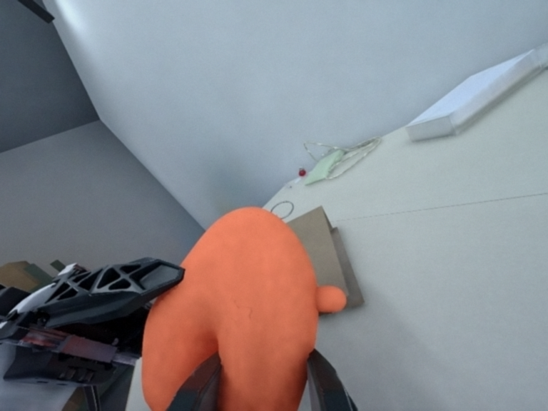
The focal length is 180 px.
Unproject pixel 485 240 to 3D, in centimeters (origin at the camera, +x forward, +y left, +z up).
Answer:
(14.5, -17.5, -2.9)

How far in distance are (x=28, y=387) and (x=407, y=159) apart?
49.6 centimetres

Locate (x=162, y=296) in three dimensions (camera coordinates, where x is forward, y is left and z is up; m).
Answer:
(0.091, 0.058, -0.047)

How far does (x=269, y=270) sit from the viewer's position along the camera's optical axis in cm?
7.6

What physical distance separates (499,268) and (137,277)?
236mm

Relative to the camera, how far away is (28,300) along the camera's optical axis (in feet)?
0.364

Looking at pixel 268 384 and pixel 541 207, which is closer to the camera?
pixel 268 384

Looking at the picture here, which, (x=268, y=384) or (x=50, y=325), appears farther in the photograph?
(x=50, y=325)

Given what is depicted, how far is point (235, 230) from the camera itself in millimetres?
94

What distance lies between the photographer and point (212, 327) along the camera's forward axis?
0.079 meters

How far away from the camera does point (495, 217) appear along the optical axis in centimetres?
15.5

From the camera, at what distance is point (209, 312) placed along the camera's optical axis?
78 millimetres

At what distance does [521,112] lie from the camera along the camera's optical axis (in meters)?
0.239

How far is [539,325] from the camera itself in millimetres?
97

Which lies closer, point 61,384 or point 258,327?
point 258,327

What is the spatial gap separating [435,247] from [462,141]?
221 millimetres

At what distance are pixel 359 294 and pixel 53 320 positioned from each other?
0.217 meters
